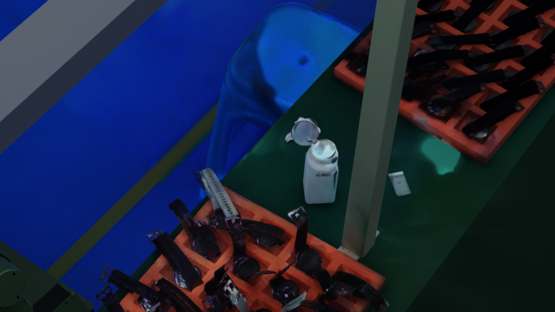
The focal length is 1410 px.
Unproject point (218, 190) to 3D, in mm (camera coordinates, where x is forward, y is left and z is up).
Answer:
(2389, 101, -59)

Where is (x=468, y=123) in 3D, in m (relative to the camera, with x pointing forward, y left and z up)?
(2.521, -0.342, 0.058)

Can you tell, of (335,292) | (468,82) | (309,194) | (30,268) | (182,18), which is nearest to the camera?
(335,292)

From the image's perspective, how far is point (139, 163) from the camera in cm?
342.4

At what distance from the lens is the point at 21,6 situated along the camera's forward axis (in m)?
3.721

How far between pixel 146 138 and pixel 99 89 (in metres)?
0.201

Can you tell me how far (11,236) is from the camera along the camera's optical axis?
3278 millimetres

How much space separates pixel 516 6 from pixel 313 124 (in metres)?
0.570

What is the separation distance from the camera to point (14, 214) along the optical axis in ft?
10.881

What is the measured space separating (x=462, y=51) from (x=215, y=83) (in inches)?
43.47

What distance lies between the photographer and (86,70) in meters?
1.236

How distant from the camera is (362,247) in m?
2.342

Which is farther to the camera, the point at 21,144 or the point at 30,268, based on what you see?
the point at 21,144

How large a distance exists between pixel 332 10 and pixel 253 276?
162.4cm

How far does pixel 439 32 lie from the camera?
8.706ft

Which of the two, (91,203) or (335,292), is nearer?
(335,292)

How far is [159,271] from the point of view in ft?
7.570
